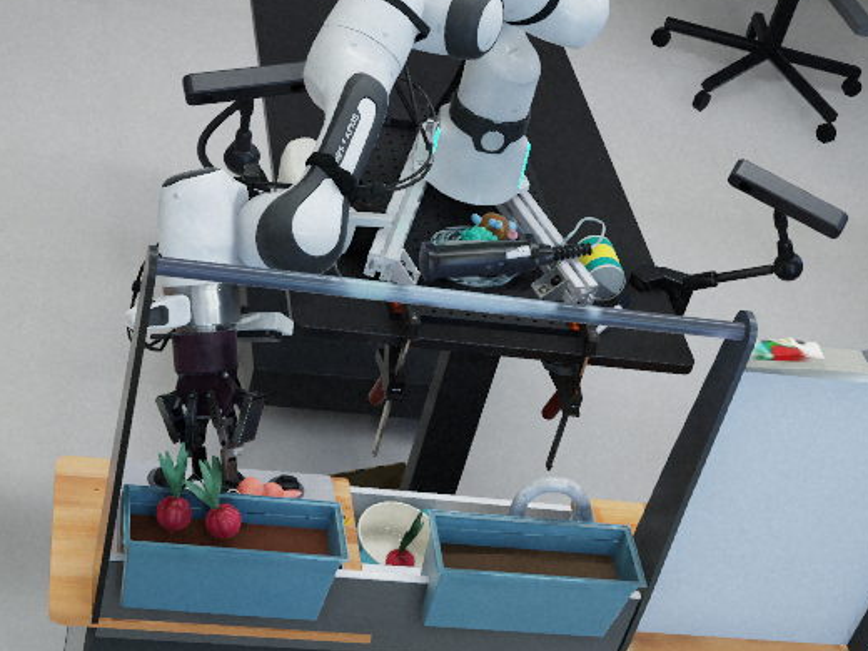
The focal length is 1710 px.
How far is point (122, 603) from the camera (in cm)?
200.3
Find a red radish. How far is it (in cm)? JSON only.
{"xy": [216, 519], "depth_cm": 199.0}
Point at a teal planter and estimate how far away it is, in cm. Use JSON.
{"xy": [576, 578], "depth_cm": 204.9}
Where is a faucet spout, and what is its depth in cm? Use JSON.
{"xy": [558, 484], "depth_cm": 210.1}
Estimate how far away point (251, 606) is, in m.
2.030
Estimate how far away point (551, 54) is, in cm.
322.0
